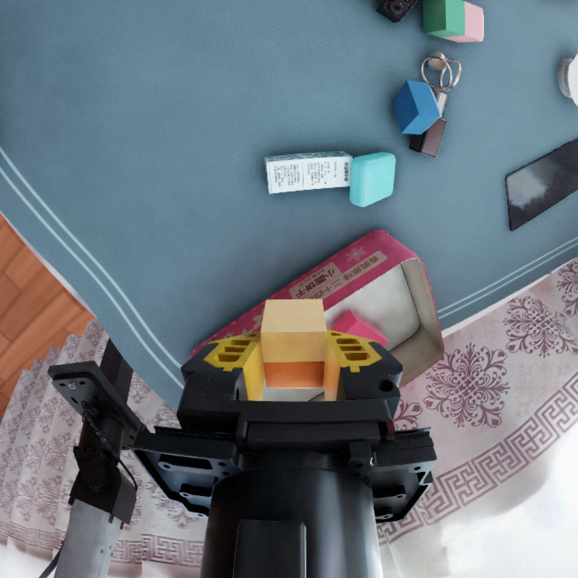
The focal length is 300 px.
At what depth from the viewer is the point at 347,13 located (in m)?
0.17

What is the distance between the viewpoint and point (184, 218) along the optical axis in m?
0.25

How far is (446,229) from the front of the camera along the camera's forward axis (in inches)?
11.74

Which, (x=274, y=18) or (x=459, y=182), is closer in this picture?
(x=274, y=18)

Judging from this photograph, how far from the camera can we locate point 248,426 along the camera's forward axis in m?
0.09

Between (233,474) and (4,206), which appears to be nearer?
(233,474)

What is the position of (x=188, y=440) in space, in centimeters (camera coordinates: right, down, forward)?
(-3.1, 4.5, 8.0)

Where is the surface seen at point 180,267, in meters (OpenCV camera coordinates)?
(-0.100, -0.020, 0.269)

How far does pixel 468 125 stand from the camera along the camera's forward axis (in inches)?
9.04

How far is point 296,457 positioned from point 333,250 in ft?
0.77

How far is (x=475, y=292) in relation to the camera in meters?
0.36

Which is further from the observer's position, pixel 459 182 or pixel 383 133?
pixel 459 182

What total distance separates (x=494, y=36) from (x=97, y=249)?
0.43 m

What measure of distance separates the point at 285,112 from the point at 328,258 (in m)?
0.14

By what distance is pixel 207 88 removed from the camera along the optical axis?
0.620 ft

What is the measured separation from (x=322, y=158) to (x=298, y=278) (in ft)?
0.38

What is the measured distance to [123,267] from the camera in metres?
0.26
